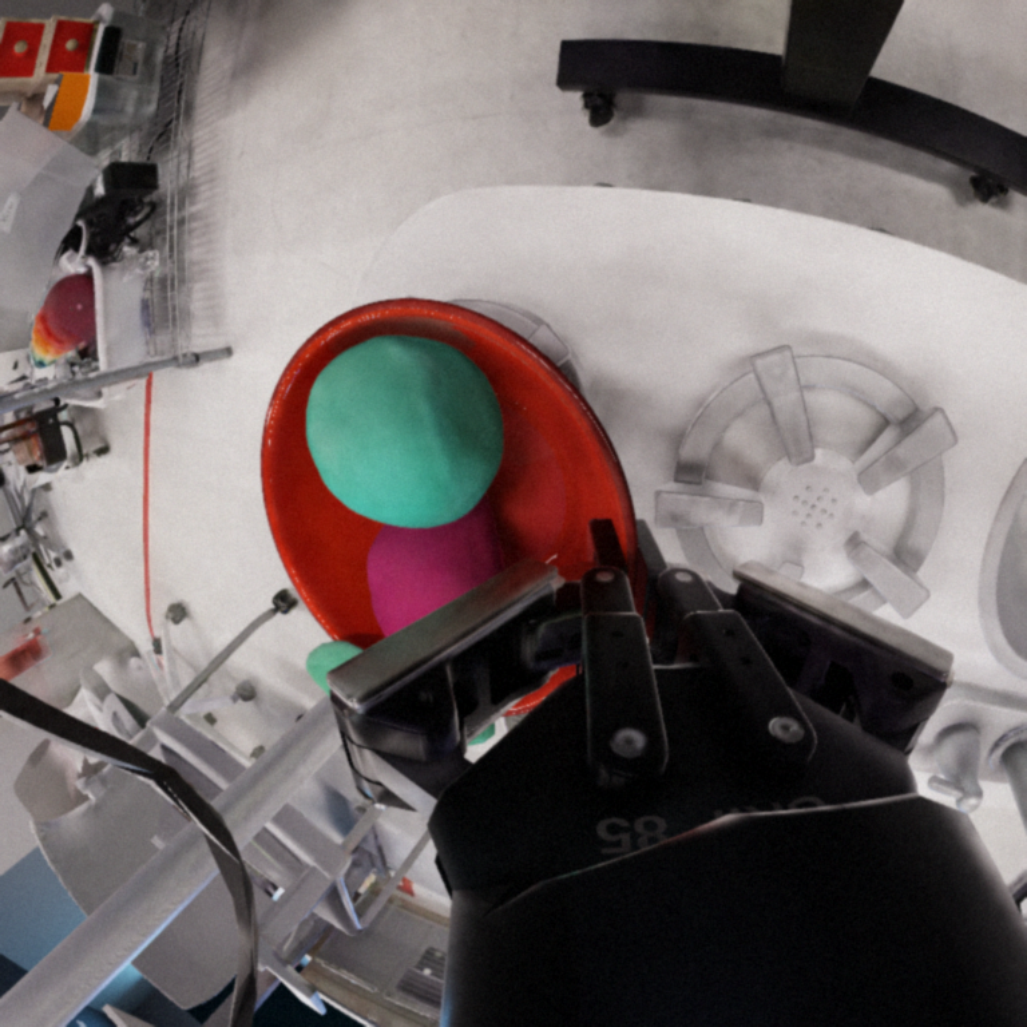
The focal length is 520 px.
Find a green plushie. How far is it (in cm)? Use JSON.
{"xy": [420, 405], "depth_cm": 14.6}
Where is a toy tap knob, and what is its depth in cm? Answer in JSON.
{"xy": [952, 765], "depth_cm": 17.6}
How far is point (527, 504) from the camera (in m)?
0.212
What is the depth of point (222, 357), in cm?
95.9
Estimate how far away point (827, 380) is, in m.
0.180
